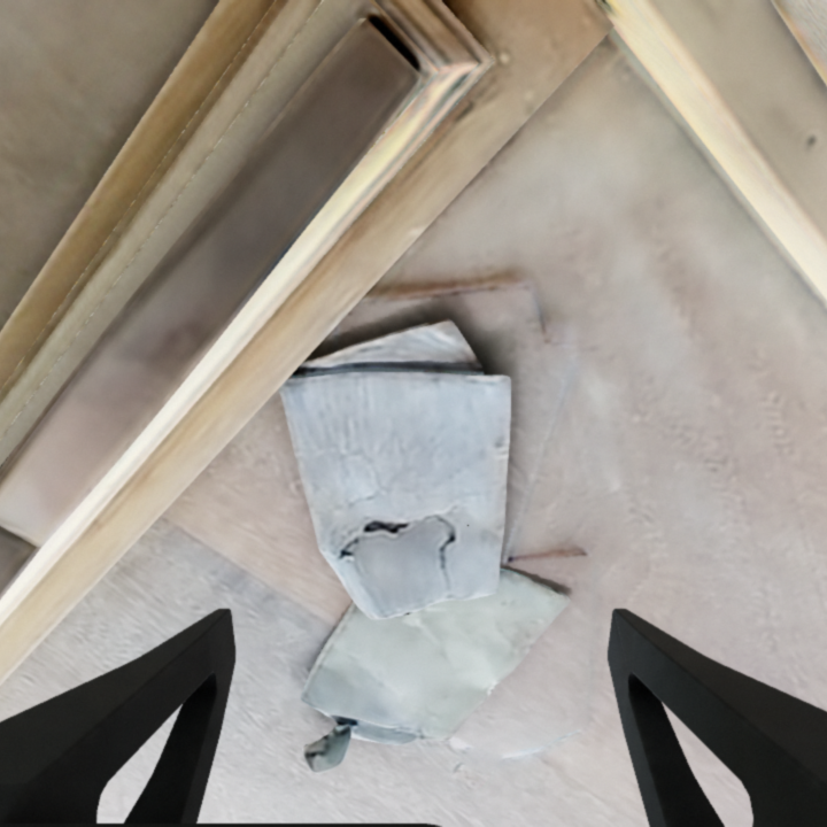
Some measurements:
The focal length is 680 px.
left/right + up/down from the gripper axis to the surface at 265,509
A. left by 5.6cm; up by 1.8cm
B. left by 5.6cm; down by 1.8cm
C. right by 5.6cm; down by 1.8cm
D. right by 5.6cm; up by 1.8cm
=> B
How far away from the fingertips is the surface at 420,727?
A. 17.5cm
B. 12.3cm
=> A
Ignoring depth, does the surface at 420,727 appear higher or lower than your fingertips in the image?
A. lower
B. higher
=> A
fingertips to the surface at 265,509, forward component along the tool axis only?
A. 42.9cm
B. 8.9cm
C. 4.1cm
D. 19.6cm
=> B
